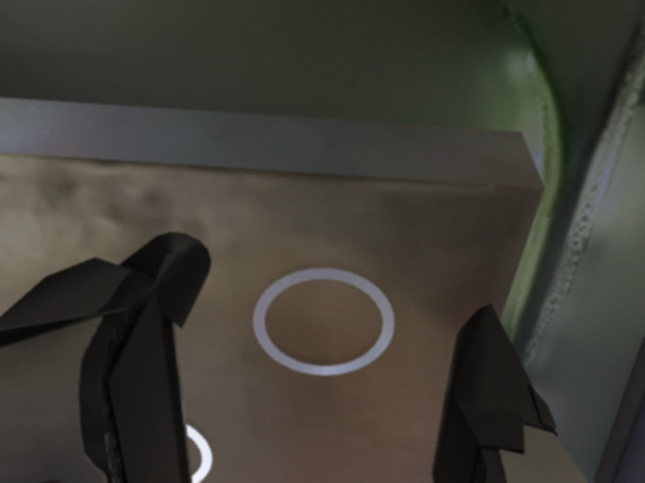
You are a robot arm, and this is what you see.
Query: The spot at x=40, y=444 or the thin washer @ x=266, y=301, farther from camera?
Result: The thin washer @ x=266, y=301 is deeper.
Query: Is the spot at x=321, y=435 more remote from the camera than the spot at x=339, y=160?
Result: Yes.
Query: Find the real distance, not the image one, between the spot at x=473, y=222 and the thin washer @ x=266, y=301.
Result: The distance is about 39 millimetres.
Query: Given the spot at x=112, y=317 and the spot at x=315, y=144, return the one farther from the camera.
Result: The more distant is the spot at x=315, y=144.
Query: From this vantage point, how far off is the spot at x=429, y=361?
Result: 147 millimetres or so.
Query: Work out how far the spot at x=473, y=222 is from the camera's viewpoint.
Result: It's roughly 127 millimetres from the lens.
